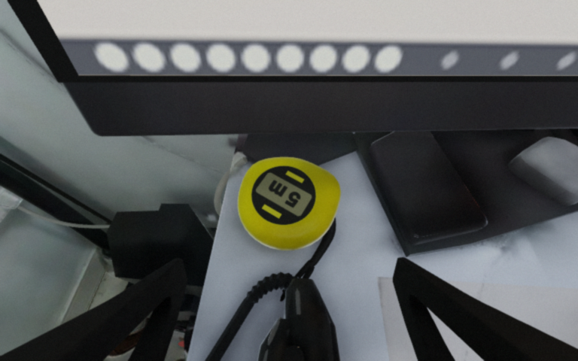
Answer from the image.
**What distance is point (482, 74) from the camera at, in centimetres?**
7.6 centimetres

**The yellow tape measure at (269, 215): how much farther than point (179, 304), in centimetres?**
4.5 centimetres

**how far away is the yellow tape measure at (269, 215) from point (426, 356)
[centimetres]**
9.5 centimetres

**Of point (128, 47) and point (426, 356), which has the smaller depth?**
point (128, 47)

